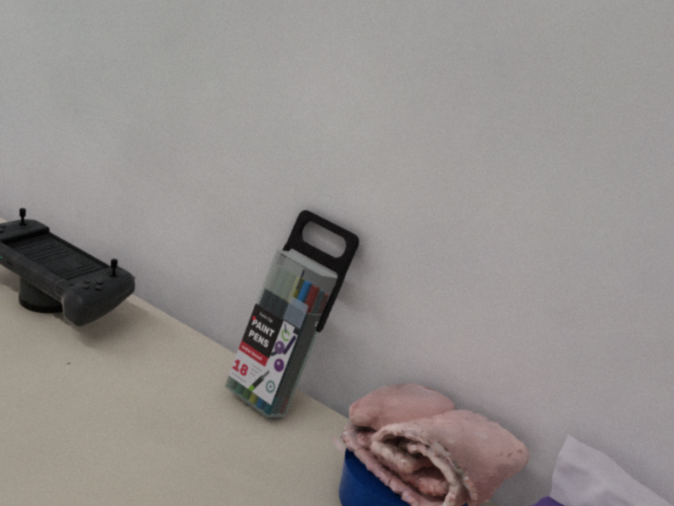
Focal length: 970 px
Can you measure the marker pen case at column 269, row 360 to the spot at column 76, row 400? (in mm) Number only.
190

Can you measure the spot at column 24, row 380 to the pink towel at column 419, row 469? (in mm) Number only.
406

Can you measure the dark grey game controller at column 15, row 241 to the spot at column 128, row 472? (in mm) Number only.
378

Can you measure the spot at column 397, row 424 to the spot at column 50, row 235? (in mm) Number only.
534

Can you measure the spot at column 126, row 336 to the spot at column 422, row 415? (in mm) Number only.
365

How much deeper does the dark grey game controller at column 15, row 241 sit in the image than the pink towel at column 419, row 469? (in mm) Number only.
296

does the marker pen case at column 269, row 360 exceed 500 mm in distance from the camera
yes

